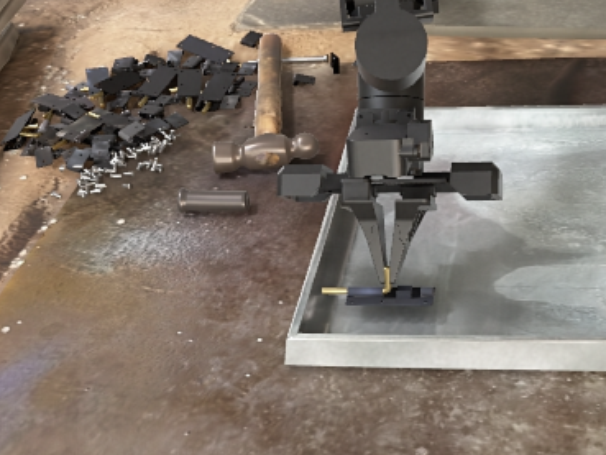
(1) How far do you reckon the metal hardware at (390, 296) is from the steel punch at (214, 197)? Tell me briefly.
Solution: Somewhere around 26 centimeters.
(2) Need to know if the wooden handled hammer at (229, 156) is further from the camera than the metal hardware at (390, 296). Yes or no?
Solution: Yes.
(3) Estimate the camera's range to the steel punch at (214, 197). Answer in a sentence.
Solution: I'd estimate 129 centimeters.
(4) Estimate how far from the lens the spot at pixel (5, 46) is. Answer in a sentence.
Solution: It's 172 centimeters away.
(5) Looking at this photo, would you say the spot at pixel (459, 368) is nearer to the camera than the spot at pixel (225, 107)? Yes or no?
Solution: Yes.
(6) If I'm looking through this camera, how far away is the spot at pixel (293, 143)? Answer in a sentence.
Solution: The camera is 136 centimeters from the spot at pixel (293, 143).
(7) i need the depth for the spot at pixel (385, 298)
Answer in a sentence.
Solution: The depth is 111 centimeters.
